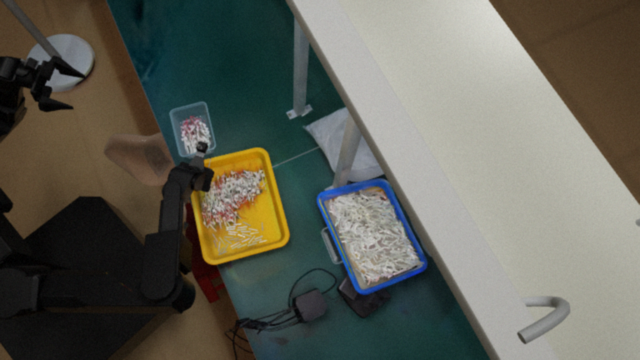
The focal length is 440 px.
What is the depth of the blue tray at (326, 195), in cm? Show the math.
True span ≈ 32.6 cm
Edges: (351, 184), (394, 283)
Span in pixels = √((394 - 351)² + (283 - 184)²) = 108 px
Distance = focal length · true span / span in pixels = 440 · 32.6 / 108 = 132.8 cm
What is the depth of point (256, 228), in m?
1.350
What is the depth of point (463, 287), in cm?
48.4
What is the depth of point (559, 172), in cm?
83.5
